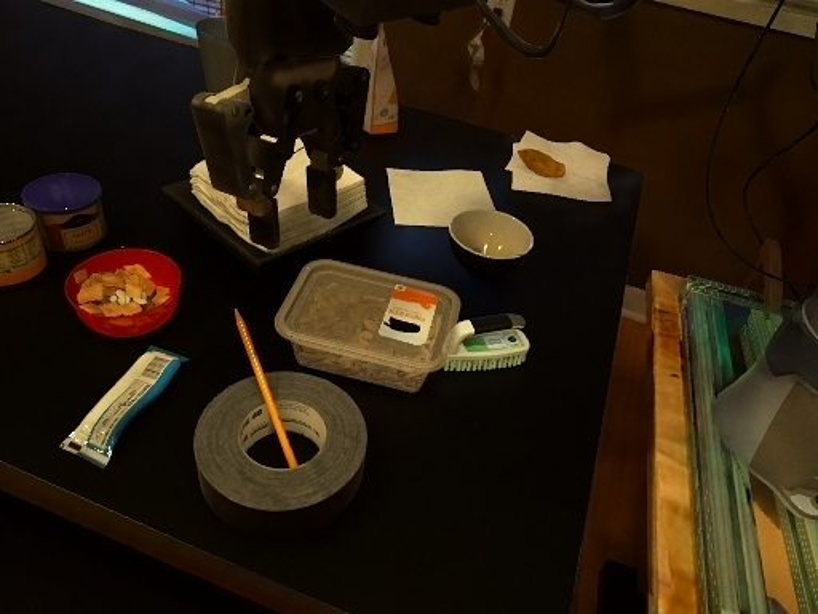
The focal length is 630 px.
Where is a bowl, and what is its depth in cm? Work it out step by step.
Pixel: (488, 229)
Opposite edges: (449, 244), (533, 244)
Size in pixels = 533 - 449 = 84 px
Actual size ≈ 11.5 cm
Distance from the camera = focal length * actual size / size in pixels = 630 * 11.5 / 84 = 86.2 cm
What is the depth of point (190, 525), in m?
0.551
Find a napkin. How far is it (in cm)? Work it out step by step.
Pixel: (583, 173)
Opposite edges: (511, 159), (606, 173)
Size in pixels = sqrt((606 - 511)^2 + (173 - 159)^2) = 96 px
Actual size ≈ 17.4 cm
Distance from the camera = focal length * actual size / size in pixels = 630 * 17.4 / 96 = 114.2 cm
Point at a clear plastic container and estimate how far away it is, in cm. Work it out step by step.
Pixel: (325, 290)
Opposite edges: (283, 303), (451, 345)
Size in pixels = sqrt((451 - 283)^2 + (345 - 303)^2) = 173 px
Actual size ≈ 18.8 cm
Distance from the camera = focal length * actual size / size in pixels = 630 * 18.8 / 173 = 68.5 cm
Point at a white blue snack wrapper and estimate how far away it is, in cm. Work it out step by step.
Pixel: (114, 410)
Opposite edges: (80, 457), (173, 353)
Size in pixels = sqrt((173 - 80)^2 + (457 - 353)^2) = 140 px
Actual size ≈ 13.8 cm
Distance from the camera = focal length * actual size / size in pixels = 630 * 13.8 / 140 = 62.1 cm
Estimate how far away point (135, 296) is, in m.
0.710
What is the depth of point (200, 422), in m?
0.574
